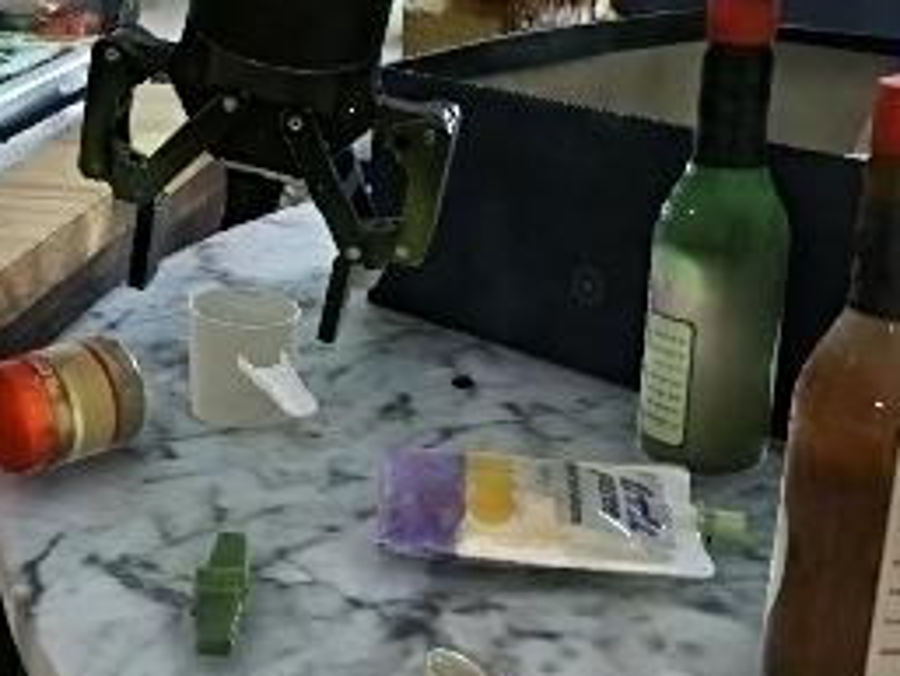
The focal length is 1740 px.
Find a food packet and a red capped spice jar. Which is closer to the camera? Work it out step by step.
Food packet: pixel (618, 537), depth ≈ 57.6 cm
Red capped spice jar: pixel (99, 397), depth ≈ 65.7 cm
Comparison: 57.6 < 65.7
Closer to the camera: food packet
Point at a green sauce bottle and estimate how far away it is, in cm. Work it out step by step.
Position in the image: (740, 285)
Opposite edges: (702, 475), (737, 46)
Size in pixels = √((737 − 702)² + (475 − 46)²) = 430 px
True size ≈ 15.8 cm
Distance from the camera = focal length × true size ÷ size in pixels = 1740 × 15.8 ÷ 430 = 63.9 cm
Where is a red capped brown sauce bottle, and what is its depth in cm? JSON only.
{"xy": [866, 513], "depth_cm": 46.9}
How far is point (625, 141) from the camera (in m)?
0.71
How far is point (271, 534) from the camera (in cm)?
61.5
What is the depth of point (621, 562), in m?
0.57
